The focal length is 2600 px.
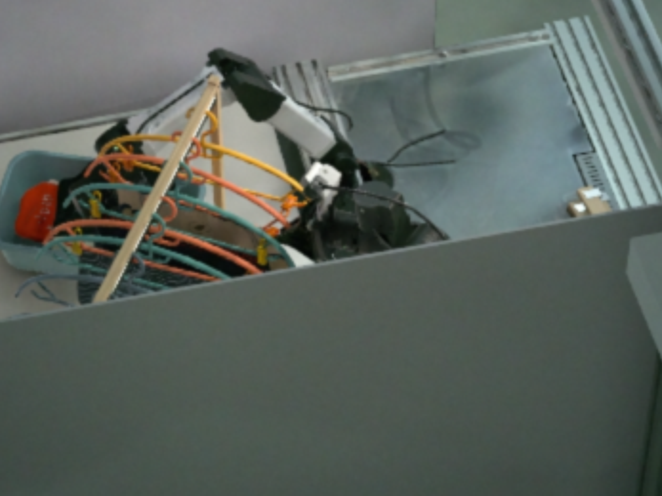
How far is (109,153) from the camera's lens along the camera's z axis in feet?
13.963

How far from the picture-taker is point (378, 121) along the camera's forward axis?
4.758 metres

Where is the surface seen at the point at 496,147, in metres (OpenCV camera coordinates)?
(0.301, -0.182, 4.714)

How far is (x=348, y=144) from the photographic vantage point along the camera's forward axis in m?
4.531

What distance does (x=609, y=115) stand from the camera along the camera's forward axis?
15.670ft

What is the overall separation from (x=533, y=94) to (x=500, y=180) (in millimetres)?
224

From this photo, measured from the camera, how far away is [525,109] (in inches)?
188.03

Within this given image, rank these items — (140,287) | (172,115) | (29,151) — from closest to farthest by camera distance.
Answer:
(140,287), (172,115), (29,151)

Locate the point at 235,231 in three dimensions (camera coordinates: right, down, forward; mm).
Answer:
(-150, -25, 4085)

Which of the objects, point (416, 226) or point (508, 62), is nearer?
point (416, 226)

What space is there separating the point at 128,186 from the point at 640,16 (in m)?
0.898

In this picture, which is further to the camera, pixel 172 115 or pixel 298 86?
pixel 298 86

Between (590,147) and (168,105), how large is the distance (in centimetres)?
86.7

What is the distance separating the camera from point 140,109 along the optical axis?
4834 mm

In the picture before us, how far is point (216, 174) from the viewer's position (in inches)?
163.46

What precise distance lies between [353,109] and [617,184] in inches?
19.79

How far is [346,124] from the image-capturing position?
4.752m

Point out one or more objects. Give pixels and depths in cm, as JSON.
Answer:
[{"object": "wooden clothes rack", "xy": [163, 187], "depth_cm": 386.1}, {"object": "orange cloth", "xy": [39, 206], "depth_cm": 453.7}]
